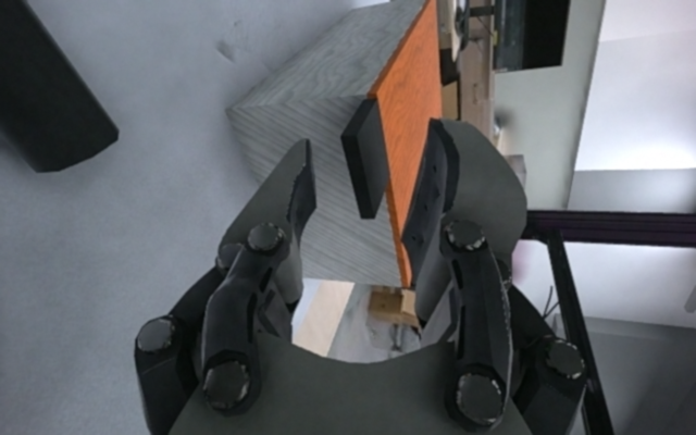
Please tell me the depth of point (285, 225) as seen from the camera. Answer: Roughly 95 mm from the viewpoint.
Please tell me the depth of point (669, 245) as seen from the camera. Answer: Roughly 1067 mm from the viewpoint.
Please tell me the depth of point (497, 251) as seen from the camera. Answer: Roughly 90 mm from the viewpoint.
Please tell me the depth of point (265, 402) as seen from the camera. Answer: Roughly 63 mm from the viewpoint.
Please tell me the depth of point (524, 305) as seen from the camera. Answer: Roughly 86 mm from the viewpoint.
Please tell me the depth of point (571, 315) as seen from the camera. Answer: Roughly 878 mm from the viewpoint.
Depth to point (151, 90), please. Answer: Roughly 123 mm from the viewpoint.
